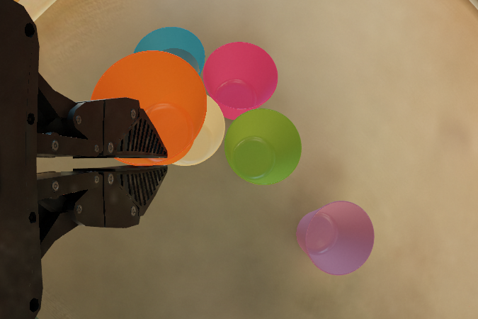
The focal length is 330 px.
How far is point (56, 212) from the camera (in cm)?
10.7
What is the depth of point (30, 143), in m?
0.068
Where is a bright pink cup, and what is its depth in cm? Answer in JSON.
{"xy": [229, 79], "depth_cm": 41.1}
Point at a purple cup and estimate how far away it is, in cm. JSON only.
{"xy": [325, 244], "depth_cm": 41.7}
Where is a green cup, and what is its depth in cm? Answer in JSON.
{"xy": [251, 155], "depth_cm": 41.0}
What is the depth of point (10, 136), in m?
0.061
